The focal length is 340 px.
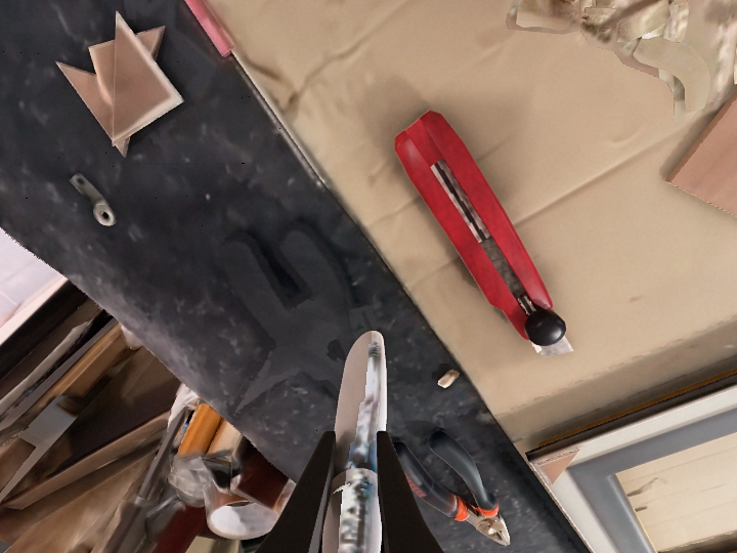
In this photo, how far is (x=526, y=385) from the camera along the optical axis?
9.49 inches

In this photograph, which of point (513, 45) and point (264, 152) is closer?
point (513, 45)

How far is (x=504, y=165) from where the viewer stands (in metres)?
0.172

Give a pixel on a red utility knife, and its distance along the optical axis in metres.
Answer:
(477, 245), 0.177 metres

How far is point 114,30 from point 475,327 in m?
0.237

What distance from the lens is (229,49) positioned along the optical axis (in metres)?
0.149

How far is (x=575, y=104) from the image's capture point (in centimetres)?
16.0

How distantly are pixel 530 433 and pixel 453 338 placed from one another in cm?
11.4

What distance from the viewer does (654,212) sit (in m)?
0.183

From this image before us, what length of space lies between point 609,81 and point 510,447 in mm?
257

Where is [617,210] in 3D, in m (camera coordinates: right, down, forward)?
(0.132, -0.035, 0.183)

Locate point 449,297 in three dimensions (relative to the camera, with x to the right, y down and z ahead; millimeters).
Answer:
(49, 13, 208)

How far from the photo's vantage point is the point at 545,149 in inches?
6.64

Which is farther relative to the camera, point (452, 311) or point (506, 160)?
point (452, 311)

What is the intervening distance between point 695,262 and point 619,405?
11.4 cm

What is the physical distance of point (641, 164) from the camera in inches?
6.77

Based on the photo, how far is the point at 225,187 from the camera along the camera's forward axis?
0.593ft

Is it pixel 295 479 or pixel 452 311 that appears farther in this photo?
pixel 295 479
